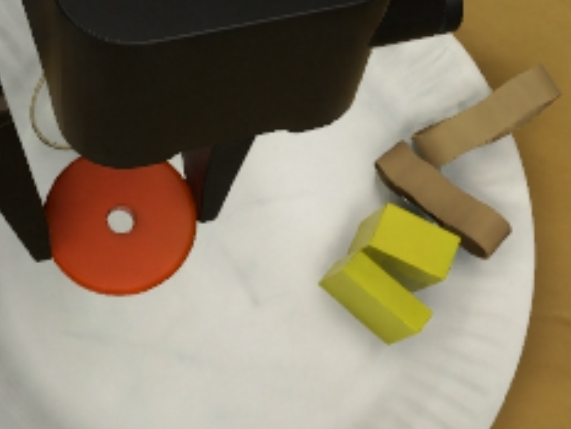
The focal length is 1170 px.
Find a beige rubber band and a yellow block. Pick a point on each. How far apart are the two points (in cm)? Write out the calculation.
Beige rubber band: at (449, 131), depth ~ 39.2 cm
Yellow block: at (403, 310), depth ~ 37.3 cm
Offset in the image plane ~ 6.1 cm
Depth offset = 39.2 - 37.3 = 1.9 cm
Total distance = sqrt(offset in the image plane**2 + depth offset**2) = sqrt(6.1**2 + 1.9**2) = 6.4 cm
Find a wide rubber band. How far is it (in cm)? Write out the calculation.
Pixel: (474, 236)
Edge pixels: (384, 153), (499, 245)
Apparent size = sqrt((499 - 384)**2 + (245 - 153)**2) = 147 px
Physical size ~ 5.1 cm
Distance = focal length * physical size / apparent size = 1170 * 5.1 / 147 = 40.6 cm
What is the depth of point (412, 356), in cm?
39.8
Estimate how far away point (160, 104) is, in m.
0.159
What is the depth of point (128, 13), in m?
0.147
